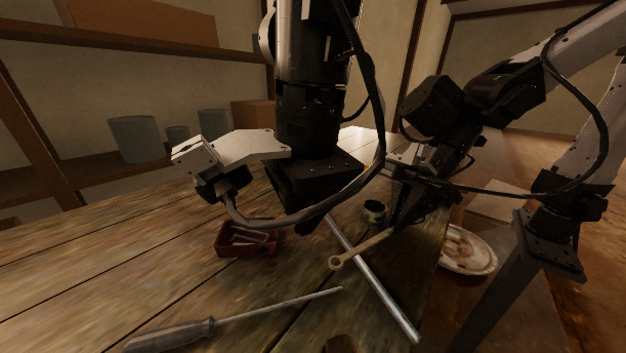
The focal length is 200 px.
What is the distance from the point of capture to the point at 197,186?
0.146m

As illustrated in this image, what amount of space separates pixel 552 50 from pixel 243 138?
396mm

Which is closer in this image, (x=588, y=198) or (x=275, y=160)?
(x=275, y=160)

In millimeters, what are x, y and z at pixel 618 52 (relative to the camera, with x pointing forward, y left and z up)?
(302, -473, 193)

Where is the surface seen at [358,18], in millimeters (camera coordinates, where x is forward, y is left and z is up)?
(125, -28, 101)

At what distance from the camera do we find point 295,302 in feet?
0.910

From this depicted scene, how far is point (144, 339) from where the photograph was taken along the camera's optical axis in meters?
0.226

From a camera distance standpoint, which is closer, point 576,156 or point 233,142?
point 233,142

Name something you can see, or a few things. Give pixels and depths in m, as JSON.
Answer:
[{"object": "thin steel screwdriver", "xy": [182, 330], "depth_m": 0.234}, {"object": "wrench", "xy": [353, 252], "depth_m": 0.291}, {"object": "long steel bar", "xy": [405, 321], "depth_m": 0.257}, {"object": "metal piston", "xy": [377, 207], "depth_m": 0.469}]

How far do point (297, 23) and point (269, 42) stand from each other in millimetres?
62

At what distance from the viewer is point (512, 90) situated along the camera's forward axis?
9.98 inches

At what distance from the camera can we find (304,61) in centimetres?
12.4

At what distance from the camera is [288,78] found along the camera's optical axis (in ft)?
0.437

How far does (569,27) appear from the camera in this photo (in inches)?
10.13

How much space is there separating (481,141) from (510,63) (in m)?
0.113

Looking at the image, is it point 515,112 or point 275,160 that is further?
point 515,112

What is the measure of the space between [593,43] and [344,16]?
1.342 feet

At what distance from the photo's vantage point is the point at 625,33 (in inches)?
9.59
